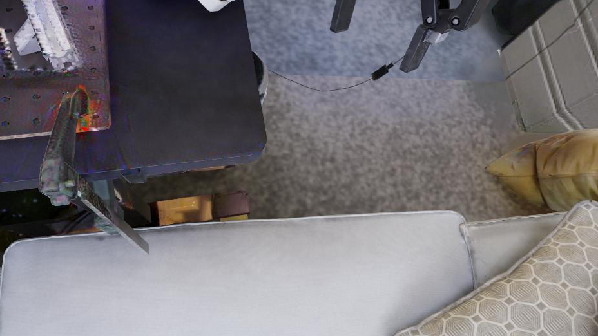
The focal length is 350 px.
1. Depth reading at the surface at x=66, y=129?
312 millimetres
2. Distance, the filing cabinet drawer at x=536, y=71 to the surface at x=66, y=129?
1529 millimetres
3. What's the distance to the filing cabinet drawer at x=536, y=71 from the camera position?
1301 millimetres
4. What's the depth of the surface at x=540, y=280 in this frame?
585 millimetres
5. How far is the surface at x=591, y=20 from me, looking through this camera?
1094 millimetres
